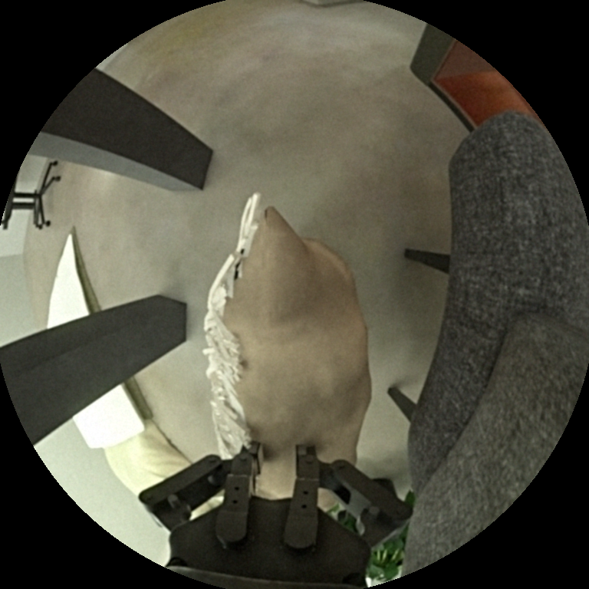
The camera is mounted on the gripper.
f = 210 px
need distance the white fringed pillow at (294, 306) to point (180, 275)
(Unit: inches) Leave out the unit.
25.0
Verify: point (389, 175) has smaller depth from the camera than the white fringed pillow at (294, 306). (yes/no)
No.
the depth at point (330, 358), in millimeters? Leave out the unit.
98
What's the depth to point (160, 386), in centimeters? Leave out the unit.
72.3
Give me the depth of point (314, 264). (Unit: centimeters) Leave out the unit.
10.8
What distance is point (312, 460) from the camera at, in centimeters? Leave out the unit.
9.5
